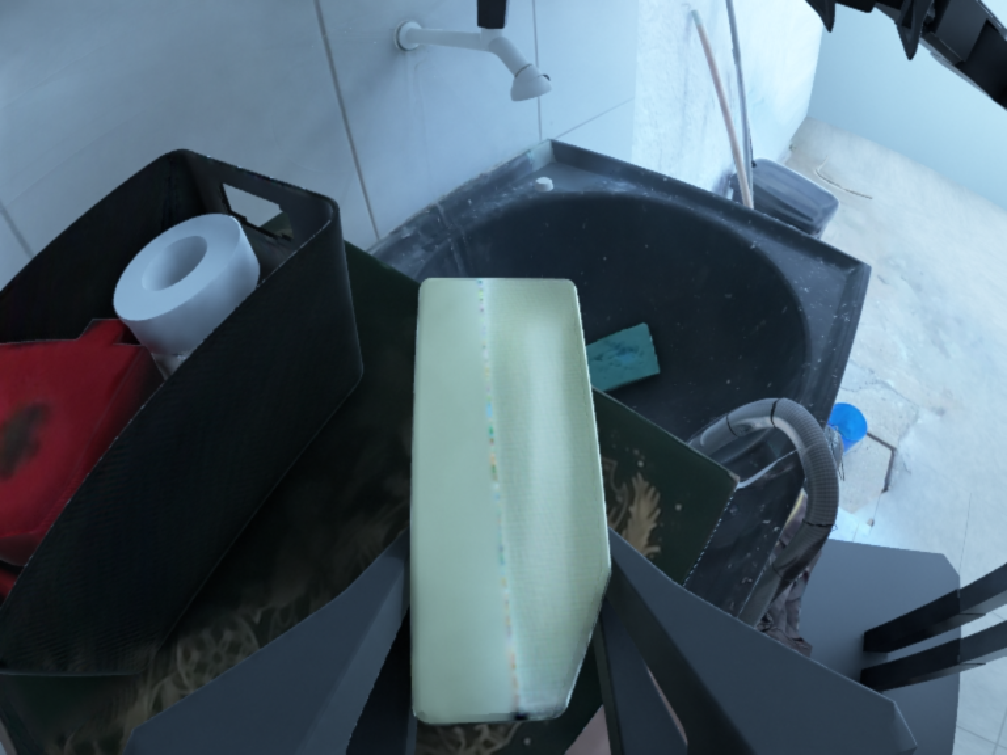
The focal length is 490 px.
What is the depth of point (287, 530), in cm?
13.2
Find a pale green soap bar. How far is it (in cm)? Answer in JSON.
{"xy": [502, 447], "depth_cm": 9.3}
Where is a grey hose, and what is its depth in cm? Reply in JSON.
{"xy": [769, 591], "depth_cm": 32.9}
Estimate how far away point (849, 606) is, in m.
0.867
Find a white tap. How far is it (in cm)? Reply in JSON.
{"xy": [491, 30], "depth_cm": 36.5}
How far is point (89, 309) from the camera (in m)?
0.134
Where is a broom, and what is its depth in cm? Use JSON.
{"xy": [699, 28], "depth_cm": 90.9}
